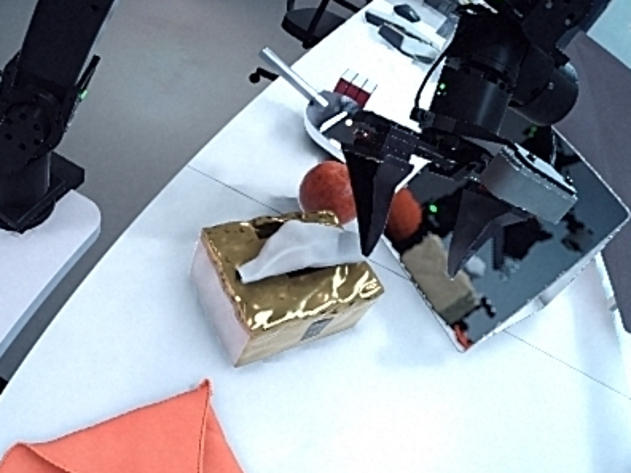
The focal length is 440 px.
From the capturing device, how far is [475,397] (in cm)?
40.1

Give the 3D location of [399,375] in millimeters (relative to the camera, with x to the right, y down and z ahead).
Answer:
(77, 128, 386)

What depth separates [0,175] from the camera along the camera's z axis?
0.955 feet

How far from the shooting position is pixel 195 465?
9.73 inches

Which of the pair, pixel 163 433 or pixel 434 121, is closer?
pixel 163 433

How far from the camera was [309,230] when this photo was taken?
1.063 ft

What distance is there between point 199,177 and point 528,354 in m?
0.44

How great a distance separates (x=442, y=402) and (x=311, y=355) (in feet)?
0.45

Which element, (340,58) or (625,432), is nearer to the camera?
(625,432)

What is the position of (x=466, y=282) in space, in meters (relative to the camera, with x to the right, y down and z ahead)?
(0.157, 0.047, 0.436)

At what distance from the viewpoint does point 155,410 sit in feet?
0.88

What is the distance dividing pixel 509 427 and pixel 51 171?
1.731 feet

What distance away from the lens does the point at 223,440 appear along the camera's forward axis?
27.6cm

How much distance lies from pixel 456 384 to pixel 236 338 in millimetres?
232

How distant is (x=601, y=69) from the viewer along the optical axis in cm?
100.5

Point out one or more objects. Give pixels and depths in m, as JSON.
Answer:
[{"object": "gold tissue box", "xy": [255, 263], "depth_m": 0.313}, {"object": "metal scoop", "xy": [322, 115], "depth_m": 0.617}]

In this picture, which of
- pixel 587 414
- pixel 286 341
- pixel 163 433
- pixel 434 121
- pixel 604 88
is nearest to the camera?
pixel 163 433

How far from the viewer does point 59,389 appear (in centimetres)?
26.0
